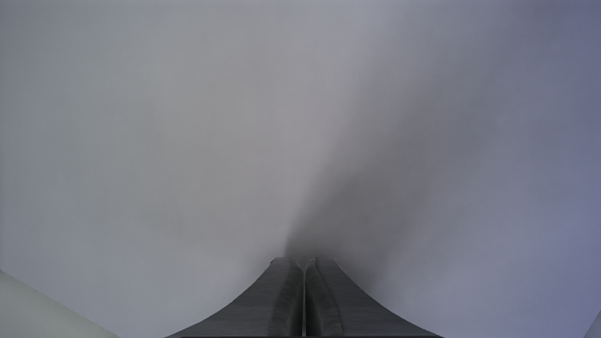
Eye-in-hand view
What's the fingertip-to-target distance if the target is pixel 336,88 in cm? 4.4 centimetres
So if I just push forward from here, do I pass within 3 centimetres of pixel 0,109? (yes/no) no
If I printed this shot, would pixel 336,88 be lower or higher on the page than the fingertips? higher
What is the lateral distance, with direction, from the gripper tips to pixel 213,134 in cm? 1.9 centimetres left
